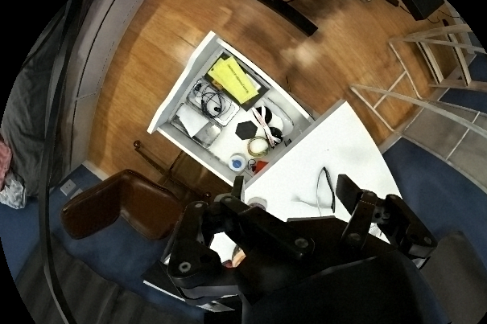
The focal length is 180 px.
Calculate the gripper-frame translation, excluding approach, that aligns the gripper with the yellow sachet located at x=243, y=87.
Left 6.5 centimetres, up 10.4 centimetres.
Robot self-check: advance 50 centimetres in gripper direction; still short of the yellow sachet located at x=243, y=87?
No.
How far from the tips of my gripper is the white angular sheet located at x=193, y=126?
~43.9 centimetres.
